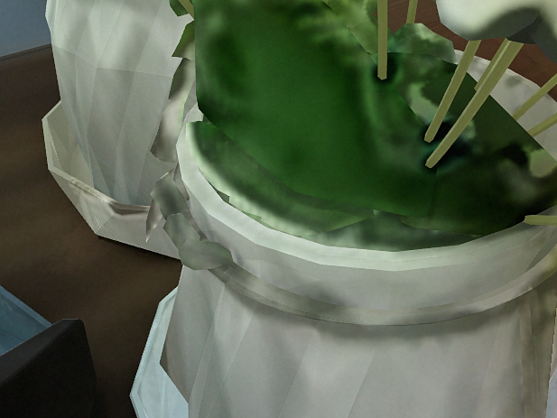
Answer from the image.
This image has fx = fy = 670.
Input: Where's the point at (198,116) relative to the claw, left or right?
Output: My answer: left.
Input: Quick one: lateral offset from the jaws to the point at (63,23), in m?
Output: 0.089 m left.
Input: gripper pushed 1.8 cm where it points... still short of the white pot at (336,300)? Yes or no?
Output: No.
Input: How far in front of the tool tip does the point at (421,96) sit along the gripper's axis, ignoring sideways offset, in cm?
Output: Approximately 3.0 cm.
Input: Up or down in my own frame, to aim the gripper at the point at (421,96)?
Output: Shift up.
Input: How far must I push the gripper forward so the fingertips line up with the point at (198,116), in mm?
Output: 44 mm more.
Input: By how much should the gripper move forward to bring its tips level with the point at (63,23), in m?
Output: About 0.116 m.
